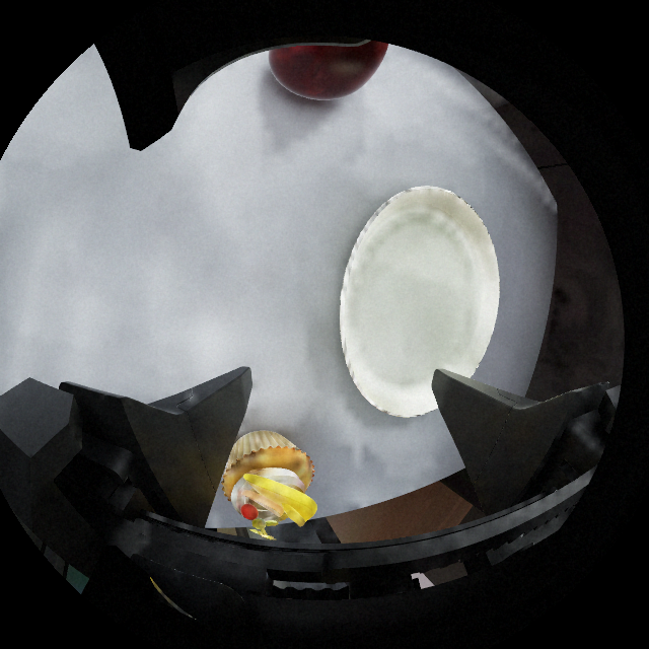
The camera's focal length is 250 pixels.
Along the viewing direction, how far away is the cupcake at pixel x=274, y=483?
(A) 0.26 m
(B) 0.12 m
B

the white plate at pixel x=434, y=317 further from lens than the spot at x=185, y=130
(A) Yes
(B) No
A

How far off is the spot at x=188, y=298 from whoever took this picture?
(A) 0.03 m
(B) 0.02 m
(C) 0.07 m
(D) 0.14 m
D

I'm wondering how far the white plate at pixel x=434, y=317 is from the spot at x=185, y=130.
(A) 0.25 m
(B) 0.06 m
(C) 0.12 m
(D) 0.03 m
A

